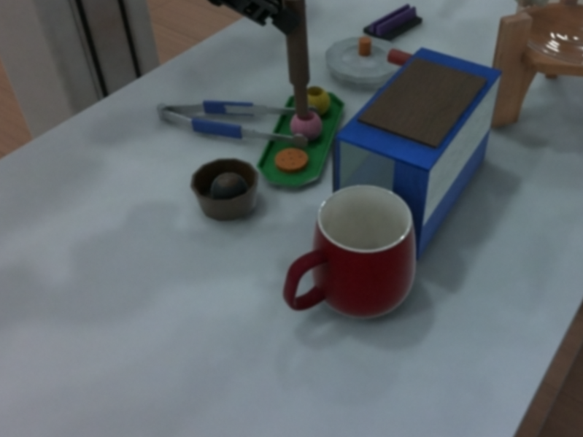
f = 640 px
Q1. how wide would u say the red cup seen at (344,263) is
(in inches) No need to be exact. Leave out the unit.
A1. 3

Q2. What's nearer the camera in this picture, the red cup seen at (344,263) or the brown slab?
A2. red cup

Q3. Please compute the straight-line distance between the pestle seen at (299,84) and the brown slab seen at (417,95). (in inches) No need to be exact. Leave out the unit.
A3. 4

Q4. What's the range from the camera to the pestle? (in inches) No need to be exact. Leave out the unit.
A4. 23

